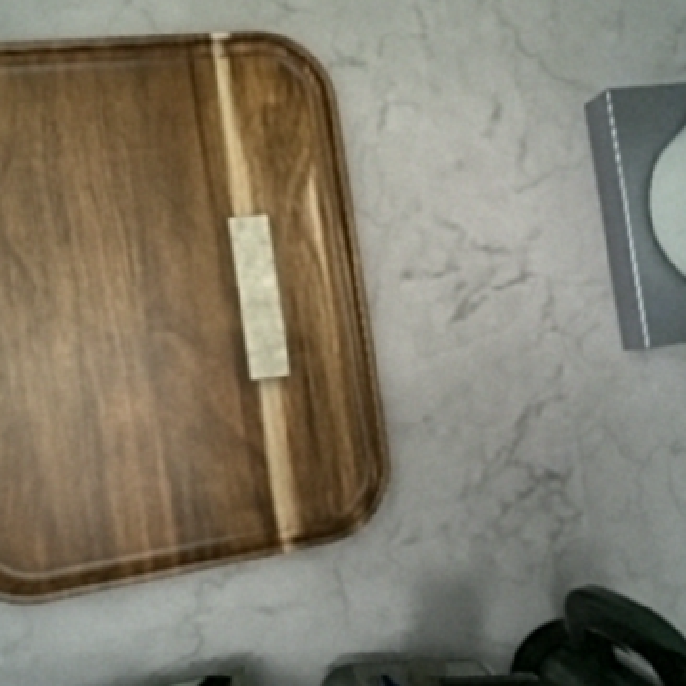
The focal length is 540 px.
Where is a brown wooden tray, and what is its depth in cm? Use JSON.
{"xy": [81, 474], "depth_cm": 39.8}
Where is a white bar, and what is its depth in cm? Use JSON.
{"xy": [255, 303], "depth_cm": 41.0}
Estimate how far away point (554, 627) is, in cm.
44.8
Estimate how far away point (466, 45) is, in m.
0.464
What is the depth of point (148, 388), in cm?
40.7
